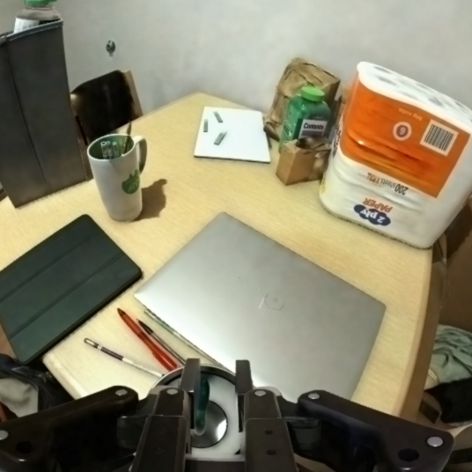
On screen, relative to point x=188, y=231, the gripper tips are lower.
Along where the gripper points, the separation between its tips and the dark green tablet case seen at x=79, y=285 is 10.6 in.
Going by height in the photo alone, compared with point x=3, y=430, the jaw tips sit higher.
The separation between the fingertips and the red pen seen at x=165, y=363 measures 9.5 in.
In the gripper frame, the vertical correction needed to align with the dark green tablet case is 0.2 in up.
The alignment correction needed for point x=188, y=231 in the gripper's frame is 2.3 in to the left and 4.0 in up.
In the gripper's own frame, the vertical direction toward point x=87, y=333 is down.
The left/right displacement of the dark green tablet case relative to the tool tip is 8.8 in to the left.
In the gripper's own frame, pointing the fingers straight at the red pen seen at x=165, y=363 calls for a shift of 2.9 in to the left and 3.4 in down.
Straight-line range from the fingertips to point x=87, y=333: 12.4 in.
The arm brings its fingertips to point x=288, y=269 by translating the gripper 4.4 in to the right, 1.4 in up and 12.2 in forward.
